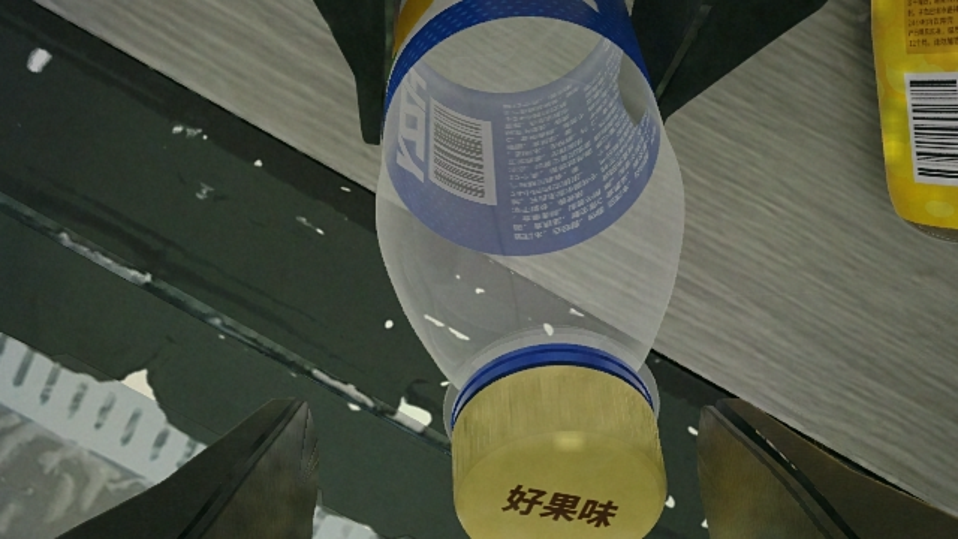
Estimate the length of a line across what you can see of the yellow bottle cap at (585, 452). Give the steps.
Real size ≈ 2.9 cm
Endpoints: (452, 452), (661, 452)
Size in the image = 661 - 452 = 209 px
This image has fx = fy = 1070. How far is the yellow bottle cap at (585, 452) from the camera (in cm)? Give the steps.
Distance = focal length * real size / size in the image = 1070 * 2.9 / 209 = 14.8 cm
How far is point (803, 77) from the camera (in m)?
0.343
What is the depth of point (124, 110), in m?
0.363
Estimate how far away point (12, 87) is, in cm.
36.4
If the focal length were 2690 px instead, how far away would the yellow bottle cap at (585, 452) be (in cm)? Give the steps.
Distance = focal length * real size / size in the image = 2690 * 2.9 / 209 = 37.3 cm
